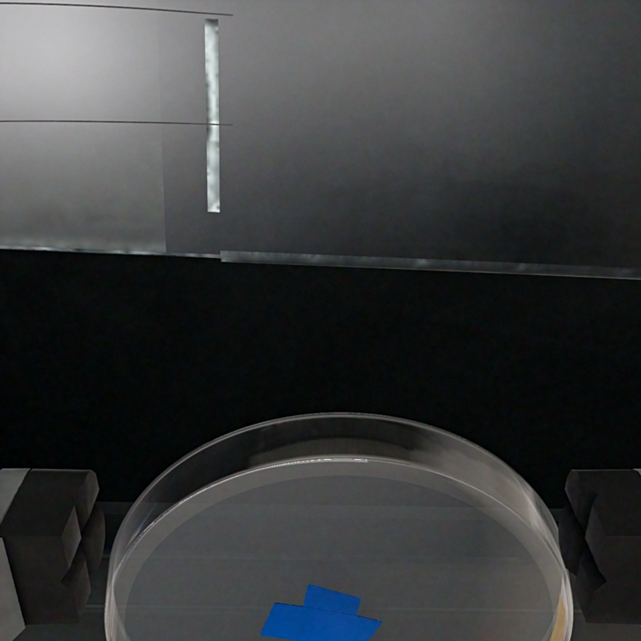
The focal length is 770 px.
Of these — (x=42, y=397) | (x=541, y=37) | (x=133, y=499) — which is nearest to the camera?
(x=541, y=37)

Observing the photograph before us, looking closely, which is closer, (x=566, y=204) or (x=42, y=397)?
(x=566, y=204)

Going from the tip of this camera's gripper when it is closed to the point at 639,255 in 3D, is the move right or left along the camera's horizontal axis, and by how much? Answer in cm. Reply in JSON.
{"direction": "right", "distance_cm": 5.1}

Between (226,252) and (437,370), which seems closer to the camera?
(226,252)

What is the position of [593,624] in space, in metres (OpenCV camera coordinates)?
(0.059, 0.066, 0.167)

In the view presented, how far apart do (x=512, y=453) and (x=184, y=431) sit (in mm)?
144

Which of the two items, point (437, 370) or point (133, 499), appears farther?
point (133, 499)

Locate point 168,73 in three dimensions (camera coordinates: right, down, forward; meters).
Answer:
(-0.022, -0.036, 0.113)

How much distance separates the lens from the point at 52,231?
12.5 cm

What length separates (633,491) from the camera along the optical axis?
4.58 inches

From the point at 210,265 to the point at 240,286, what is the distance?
1.4cm

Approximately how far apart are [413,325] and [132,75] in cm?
20.9

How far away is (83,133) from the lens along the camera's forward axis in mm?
118

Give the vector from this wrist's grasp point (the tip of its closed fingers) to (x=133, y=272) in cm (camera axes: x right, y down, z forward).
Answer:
(-7.4, -4.8, 16.8)

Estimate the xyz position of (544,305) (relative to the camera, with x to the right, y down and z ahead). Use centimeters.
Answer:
(8.8, -0.6, 30.5)

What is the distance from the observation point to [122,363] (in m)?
0.32

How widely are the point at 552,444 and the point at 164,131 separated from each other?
268 mm

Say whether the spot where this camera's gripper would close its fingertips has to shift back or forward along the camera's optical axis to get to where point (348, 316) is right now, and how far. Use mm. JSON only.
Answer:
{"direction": "forward", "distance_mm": 178}

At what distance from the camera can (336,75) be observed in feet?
0.37

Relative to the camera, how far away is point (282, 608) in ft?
0.49

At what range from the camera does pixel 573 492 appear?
122 millimetres

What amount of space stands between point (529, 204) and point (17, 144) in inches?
3.16

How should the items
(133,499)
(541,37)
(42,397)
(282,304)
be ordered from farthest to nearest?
1. (133,499)
2. (42,397)
3. (282,304)
4. (541,37)

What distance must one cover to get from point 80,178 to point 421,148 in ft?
0.17

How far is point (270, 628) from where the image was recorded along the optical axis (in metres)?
0.15

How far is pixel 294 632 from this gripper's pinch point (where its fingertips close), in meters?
0.04

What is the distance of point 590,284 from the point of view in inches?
11.83
